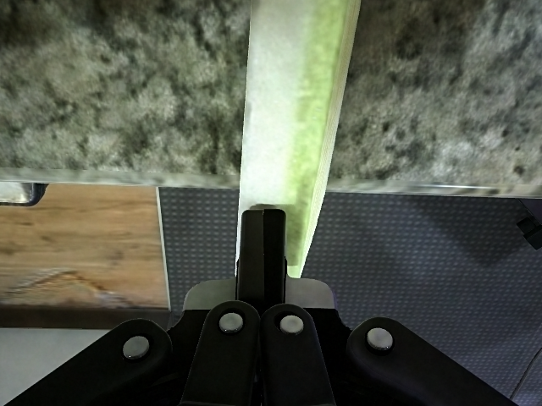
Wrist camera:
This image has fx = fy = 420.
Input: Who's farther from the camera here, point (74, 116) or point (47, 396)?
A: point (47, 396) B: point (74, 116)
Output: B: point (74, 116)
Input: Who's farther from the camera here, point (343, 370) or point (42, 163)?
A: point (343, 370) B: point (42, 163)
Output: B: point (42, 163)
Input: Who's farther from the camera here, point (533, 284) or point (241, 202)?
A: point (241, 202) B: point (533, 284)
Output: B: point (533, 284)
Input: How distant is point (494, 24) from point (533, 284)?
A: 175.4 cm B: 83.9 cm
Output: A: 175.4 cm
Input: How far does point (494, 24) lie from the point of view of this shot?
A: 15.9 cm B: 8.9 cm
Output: A: 15.9 cm
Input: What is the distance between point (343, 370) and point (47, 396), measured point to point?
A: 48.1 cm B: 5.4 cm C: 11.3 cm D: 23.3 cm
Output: B: 5.4 cm
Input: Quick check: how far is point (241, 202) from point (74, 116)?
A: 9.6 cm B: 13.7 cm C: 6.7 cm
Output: A: 9.6 cm
